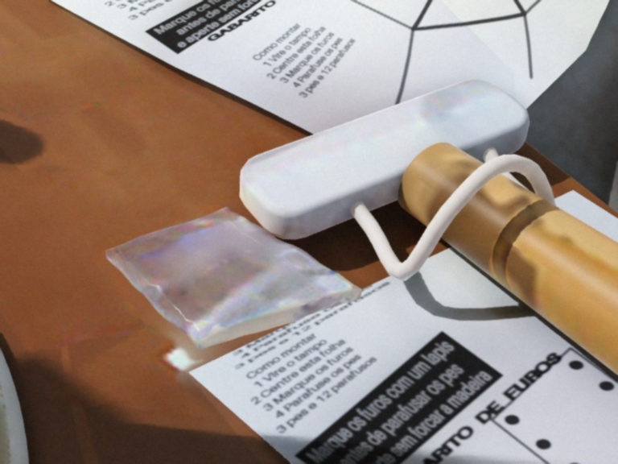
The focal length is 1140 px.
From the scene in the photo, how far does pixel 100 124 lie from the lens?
559mm

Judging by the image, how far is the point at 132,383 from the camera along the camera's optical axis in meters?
0.442

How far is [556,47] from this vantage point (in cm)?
52.8

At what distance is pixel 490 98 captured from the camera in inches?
21.27

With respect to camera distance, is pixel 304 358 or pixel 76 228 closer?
pixel 304 358

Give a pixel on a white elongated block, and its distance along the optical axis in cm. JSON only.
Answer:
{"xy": [297, 191], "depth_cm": 48.4}

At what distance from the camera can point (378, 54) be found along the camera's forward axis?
572mm

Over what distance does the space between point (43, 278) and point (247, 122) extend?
5.50 inches

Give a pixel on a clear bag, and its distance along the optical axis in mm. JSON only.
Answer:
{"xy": [226, 262], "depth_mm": 472}

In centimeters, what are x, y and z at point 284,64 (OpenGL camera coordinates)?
(-1.3, 8.5, -58.0)

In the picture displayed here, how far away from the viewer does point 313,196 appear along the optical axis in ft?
1.581

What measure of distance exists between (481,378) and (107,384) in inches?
5.78

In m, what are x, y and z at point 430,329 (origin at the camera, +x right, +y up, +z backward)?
(0.050, -0.040, -0.467)

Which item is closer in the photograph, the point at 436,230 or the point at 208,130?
the point at 436,230

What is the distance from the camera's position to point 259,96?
56.9cm

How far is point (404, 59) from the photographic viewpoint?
56.7 cm

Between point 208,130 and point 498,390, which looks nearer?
point 498,390

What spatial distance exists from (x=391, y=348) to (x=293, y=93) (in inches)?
6.50

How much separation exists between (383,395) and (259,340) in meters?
0.056
